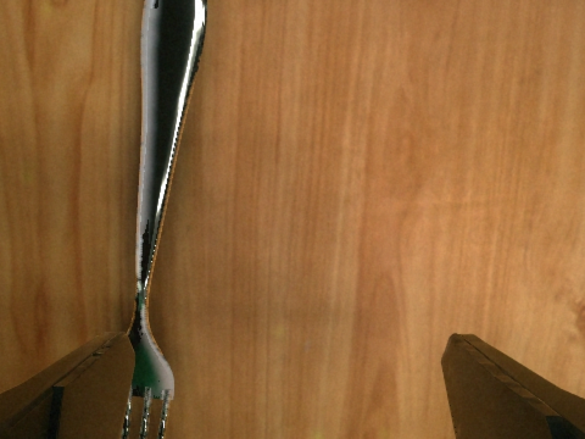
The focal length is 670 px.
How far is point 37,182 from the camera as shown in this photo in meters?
0.188

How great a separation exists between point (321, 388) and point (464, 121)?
0.088m

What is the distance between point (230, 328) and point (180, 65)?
0.252 feet

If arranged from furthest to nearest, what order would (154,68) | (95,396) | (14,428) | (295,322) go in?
1. (295,322)
2. (154,68)
3. (95,396)
4. (14,428)

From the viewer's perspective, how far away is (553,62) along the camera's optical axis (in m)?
0.184

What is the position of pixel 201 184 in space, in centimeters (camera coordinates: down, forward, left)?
(-1.0, 18.9, 2.6)

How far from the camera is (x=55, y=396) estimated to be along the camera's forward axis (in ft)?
0.349

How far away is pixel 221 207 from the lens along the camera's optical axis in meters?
0.191

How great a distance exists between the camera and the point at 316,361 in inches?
7.91

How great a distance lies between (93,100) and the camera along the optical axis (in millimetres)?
184

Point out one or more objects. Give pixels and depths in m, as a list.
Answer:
- silver fork [161, 38]: 0.177 m

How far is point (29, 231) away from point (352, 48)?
105 mm

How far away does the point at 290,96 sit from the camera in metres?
0.185

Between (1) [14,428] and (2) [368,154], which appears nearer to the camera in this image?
(1) [14,428]

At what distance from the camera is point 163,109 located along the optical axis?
0.178 m

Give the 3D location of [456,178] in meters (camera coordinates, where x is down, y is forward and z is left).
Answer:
(-0.011, 0.190, -0.046)

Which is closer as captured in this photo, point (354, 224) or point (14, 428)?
point (14, 428)

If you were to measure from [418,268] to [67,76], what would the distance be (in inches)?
4.42
